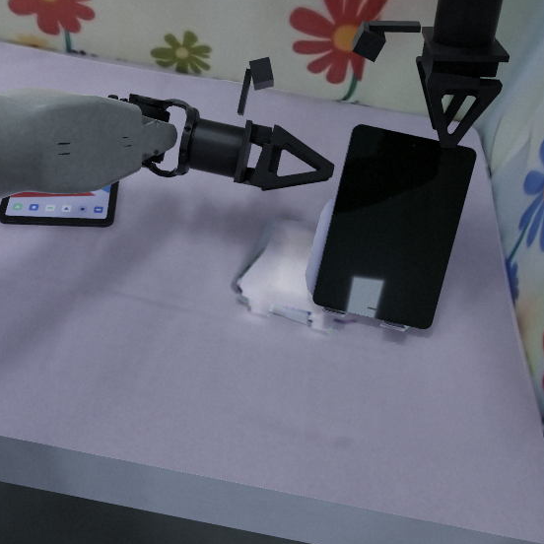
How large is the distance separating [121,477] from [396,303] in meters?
0.34

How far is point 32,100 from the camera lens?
18.50 inches

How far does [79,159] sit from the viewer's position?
505 millimetres

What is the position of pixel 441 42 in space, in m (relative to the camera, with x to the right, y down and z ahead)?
(0.160, -0.217, 0.533)

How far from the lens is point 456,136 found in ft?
1.89

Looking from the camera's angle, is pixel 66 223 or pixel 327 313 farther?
pixel 66 223

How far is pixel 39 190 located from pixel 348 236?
1.066 ft

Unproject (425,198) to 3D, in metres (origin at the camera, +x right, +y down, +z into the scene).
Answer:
(0.168, -0.081, 0.624)

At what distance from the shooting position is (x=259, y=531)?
0.65m

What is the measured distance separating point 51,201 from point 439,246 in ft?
1.53

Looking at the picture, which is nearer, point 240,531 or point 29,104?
point 29,104

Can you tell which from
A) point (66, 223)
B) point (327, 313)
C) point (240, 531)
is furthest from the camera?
point (240, 531)

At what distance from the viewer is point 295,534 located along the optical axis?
0.64 m

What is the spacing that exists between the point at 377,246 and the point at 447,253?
0.08 m

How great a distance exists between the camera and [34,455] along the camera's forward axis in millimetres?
553

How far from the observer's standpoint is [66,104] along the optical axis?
0.48 m

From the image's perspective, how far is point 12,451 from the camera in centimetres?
55.4
